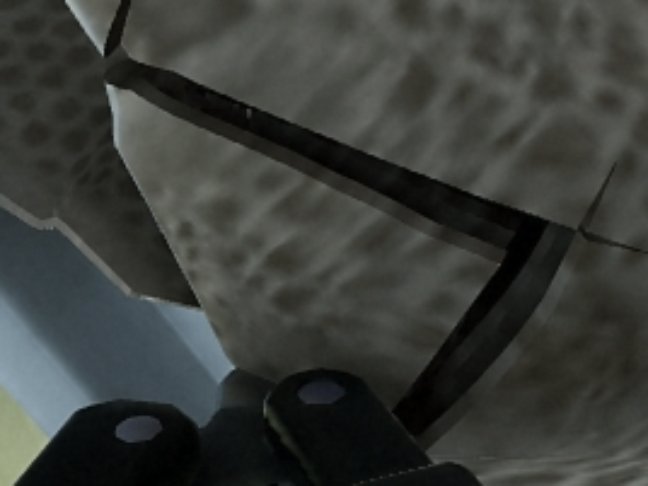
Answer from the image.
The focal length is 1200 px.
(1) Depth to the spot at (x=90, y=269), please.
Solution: Approx. 18.2 centimetres
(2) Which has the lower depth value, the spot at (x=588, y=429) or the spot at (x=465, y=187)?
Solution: The spot at (x=465, y=187)
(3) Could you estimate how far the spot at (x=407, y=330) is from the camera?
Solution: Approx. 12.4 centimetres
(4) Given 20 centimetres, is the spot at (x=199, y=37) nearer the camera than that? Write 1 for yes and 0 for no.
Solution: 1
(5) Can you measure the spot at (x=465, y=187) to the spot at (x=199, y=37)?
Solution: Approx. 2.9 centimetres
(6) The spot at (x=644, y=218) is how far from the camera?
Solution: Approx. 12.0 centimetres
